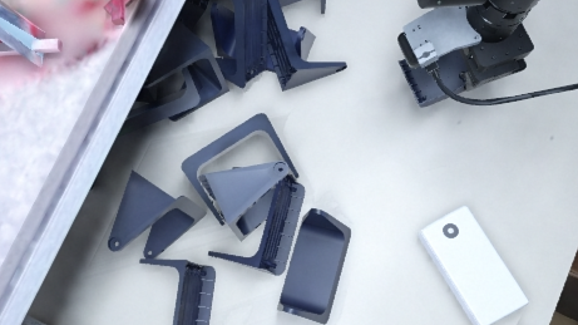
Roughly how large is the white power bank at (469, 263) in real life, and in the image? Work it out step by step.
Physical size ≈ 14.9 cm
Edges: (441, 217), (503, 317)
Apparent size = √((503 - 441)² + (317 - 217)²) = 118 px
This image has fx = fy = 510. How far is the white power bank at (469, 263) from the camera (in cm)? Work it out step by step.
Distance = focal length · physical size / apparent size = 510 · 14.9 / 118 = 64.4 cm
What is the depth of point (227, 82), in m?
0.787
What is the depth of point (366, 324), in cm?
69.9
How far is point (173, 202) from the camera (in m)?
0.617
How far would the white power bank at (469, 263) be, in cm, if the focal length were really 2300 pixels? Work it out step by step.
Distance = focal length · physical size / apparent size = 2300 · 14.9 / 118 = 290.4 cm
